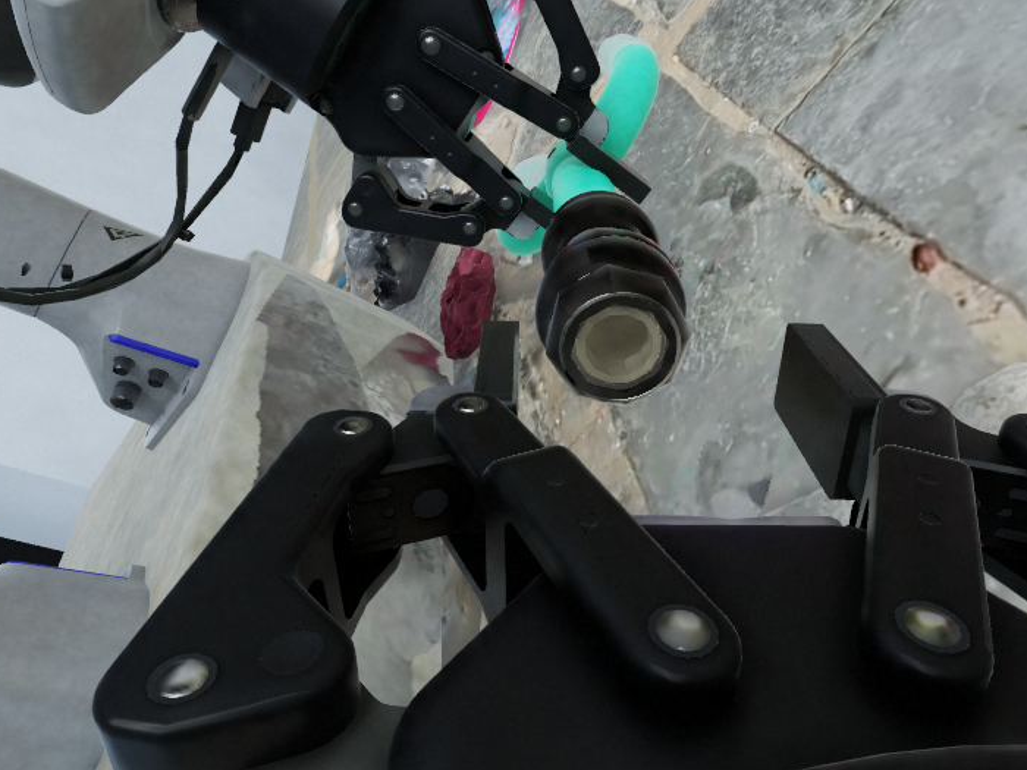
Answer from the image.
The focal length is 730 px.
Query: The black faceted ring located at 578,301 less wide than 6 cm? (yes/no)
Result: Yes.
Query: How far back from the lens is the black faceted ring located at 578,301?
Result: Estimated at 16.7 cm.
